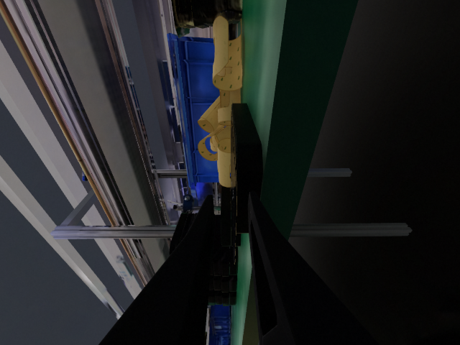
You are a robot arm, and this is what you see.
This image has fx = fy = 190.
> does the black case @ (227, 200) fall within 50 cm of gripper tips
yes
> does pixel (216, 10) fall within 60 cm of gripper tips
yes
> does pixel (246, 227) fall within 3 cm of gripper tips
no
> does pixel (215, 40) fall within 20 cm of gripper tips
no
